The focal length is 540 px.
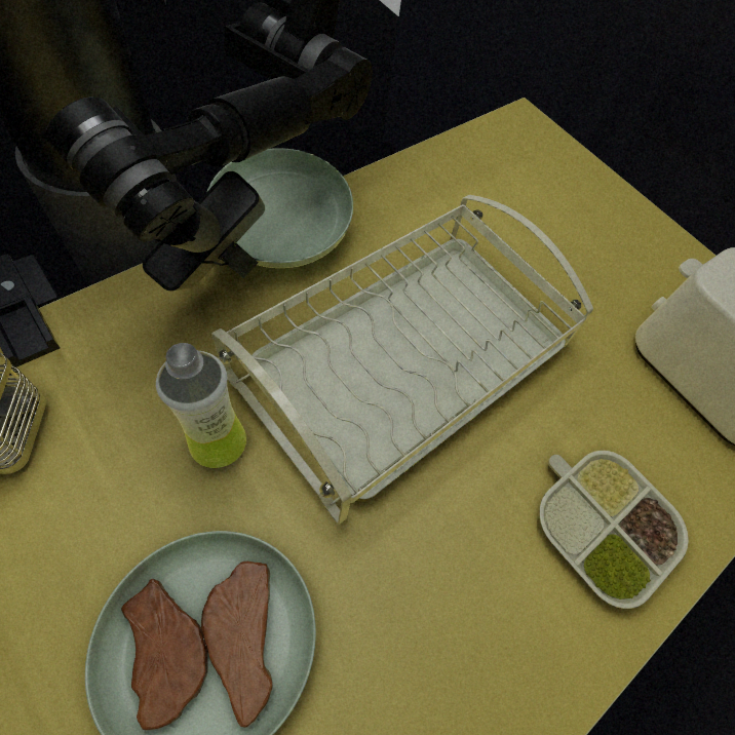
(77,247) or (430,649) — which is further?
(77,247)

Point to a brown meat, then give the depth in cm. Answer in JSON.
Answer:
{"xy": [175, 650], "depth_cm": 53.0}

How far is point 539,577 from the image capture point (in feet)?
1.973

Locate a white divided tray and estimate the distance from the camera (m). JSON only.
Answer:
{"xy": [581, 517], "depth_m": 0.622}

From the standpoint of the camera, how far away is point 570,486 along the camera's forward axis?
0.645 m

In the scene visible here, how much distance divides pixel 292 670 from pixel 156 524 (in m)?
0.209

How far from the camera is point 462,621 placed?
1.883 ft

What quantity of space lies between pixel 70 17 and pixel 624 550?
2.646 feet

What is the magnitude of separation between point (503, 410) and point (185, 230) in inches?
17.14

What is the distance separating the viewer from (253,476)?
635 millimetres

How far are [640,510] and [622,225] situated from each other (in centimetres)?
50.7

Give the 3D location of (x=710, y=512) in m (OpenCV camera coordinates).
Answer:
(0.437, 0.184, 0.653)

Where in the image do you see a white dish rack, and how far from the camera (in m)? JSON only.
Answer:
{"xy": [259, 377], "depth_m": 0.549}

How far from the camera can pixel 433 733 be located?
1.719 feet

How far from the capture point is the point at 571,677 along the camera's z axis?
0.554m

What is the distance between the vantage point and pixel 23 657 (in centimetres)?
53.6

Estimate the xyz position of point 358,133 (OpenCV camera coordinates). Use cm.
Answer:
(-2.8, -89.2, 206.3)

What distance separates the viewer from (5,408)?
63.2 centimetres

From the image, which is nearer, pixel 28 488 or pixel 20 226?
pixel 28 488
